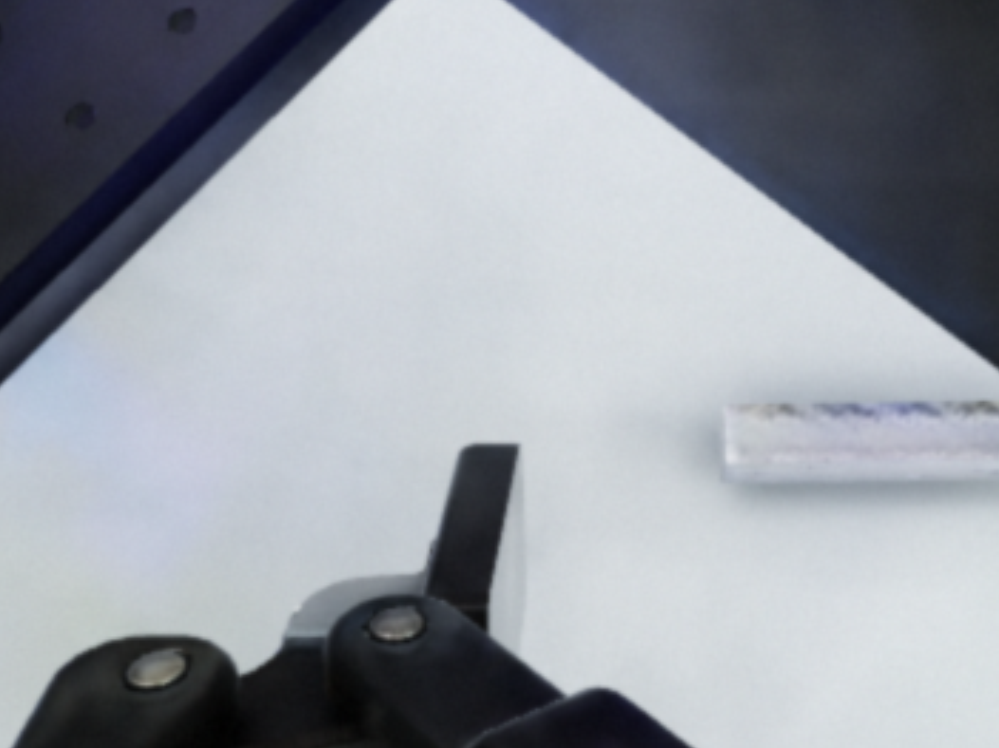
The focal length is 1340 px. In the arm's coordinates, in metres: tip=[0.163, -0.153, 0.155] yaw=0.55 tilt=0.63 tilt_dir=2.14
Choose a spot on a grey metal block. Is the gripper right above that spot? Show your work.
Grey metal block: pixel (841, 430)
Spot straight below the gripper: (810, 540)
Gap right in the picture ≈ 0.004 m
Gap up in the picture ≈ 0.015 m
Picture right, in the arm's axes = (cos(yaw), sin(yaw)) = (cos(0.55), sin(0.55)) = (0.853, 0.523)
Picture up, in the arm's axes = (-sin(yaw), cos(yaw)) = (-0.523, 0.853)
Move = gap right × picture right + gap up × picture up = 0.004 × (0.853, 0.523) + 0.015 × (-0.523, 0.853) = (-0.004, 0.015) m
New position = tip + move = (0.163, -0.153) + (-0.004, 0.015) = (0.159, -0.138) m
Distance to move = √((-0.004)² + 0.015²) = 0.016 m
Lined up (within 0.02 m)? 0.016 < 0.02, so yes
